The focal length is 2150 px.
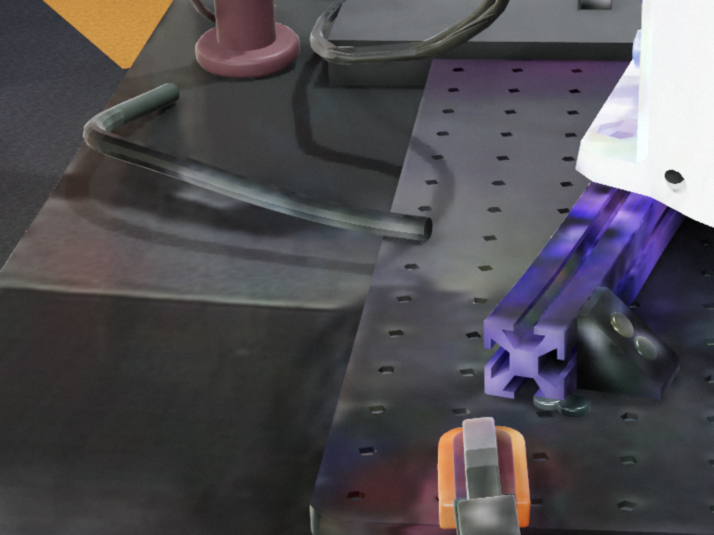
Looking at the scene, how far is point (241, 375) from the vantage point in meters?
0.701

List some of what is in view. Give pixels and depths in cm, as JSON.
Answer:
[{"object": "grey-green cord", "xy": [385, 227], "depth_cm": 76.6}]

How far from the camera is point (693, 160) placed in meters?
0.663

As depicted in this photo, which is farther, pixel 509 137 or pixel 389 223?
pixel 509 137

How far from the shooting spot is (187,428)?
669 mm

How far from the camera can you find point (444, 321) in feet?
2.317

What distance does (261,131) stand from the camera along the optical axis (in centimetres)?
90.4

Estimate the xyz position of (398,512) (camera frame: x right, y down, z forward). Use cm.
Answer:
(1.2, 6.8, 60.0)

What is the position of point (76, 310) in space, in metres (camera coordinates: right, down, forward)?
(-0.098, 0.015, 0.752)

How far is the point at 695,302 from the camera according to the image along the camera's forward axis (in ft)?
2.336

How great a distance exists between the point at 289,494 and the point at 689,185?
0.157m

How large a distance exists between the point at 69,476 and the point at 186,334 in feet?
0.326

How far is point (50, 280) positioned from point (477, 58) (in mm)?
250

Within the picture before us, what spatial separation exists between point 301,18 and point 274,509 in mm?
460

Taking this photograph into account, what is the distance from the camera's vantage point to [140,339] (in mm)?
729

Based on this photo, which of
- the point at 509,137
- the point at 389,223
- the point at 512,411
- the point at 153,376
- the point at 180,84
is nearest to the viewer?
the point at 512,411

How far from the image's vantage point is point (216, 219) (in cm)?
82.1

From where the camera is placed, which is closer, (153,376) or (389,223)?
(153,376)
